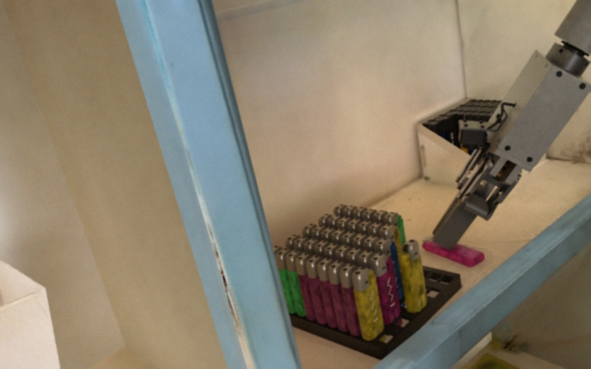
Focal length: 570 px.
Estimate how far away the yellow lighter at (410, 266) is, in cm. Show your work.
True span ≈ 6.8 cm
Edges: (406, 241), (418, 311)
Span in the image = √((418 − 406)² + (311 − 241)²) = 71 px
Depth = focal length × true span / span in the image = 570 × 6.8 / 71 = 54.6 cm
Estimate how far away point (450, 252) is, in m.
0.62
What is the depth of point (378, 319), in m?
0.50
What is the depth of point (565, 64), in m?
0.52
